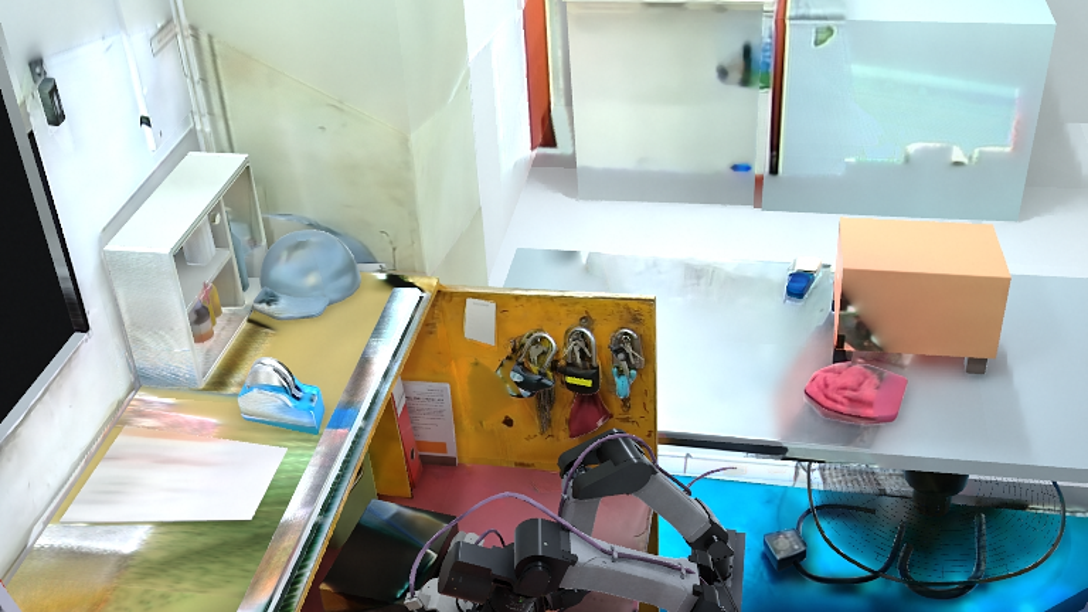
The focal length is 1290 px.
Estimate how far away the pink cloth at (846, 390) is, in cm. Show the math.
Actual size ≈ 19.2 cm
Opposite edges: (807, 383), (902, 401)
Apparent size = √((902 − 807)² + (401 − 383)²) = 97 px
Distance = focal length × actual size / apparent size = 1290 × 19.2 / 97 = 255.3 cm
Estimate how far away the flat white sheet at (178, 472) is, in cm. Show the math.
Actual size ≈ 28.4 cm
Opposite edges: (90, 474), (276, 471)
Apparent size = √((276 − 90)² + (474 − 471)²) = 186 px
Distance = focal length × actual size / apparent size = 1290 × 28.4 / 186 = 197.0 cm
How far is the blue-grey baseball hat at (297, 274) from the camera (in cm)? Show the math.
Actual size ≈ 18.0 cm
Opposite edges: (260, 274), (361, 274)
Apparent size = 361 − 260 = 101 px
Distance = focal length × actual size / apparent size = 1290 × 18.0 / 101 = 229.9 cm
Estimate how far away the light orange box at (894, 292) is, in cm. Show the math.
Actual size ≈ 35.4 cm
Opposite edges: (833, 288), (1007, 300)
Apparent size = √((1007 − 833)² + (300 − 288)²) = 174 px
Distance = focal length × actual size / apparent size = 1290 × 35.4 / 174 = 262.4 cm
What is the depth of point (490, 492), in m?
2.53
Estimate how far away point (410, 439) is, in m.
2.52
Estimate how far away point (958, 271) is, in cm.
254.4
